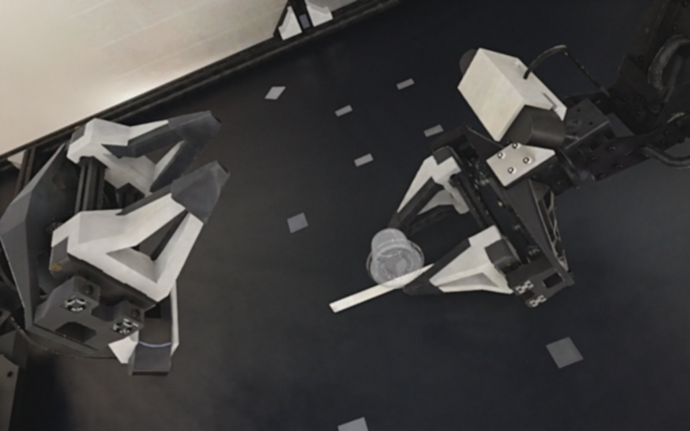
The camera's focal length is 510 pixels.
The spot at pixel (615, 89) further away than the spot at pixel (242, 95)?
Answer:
nope
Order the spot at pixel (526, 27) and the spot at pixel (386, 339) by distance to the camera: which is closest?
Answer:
the spot at pixel (386, 339)
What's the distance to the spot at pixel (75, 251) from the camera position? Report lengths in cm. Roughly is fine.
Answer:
25 centimeters
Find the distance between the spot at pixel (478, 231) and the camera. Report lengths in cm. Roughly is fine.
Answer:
46 centimeters
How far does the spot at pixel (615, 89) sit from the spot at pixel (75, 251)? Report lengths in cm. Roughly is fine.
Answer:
36 centimeters
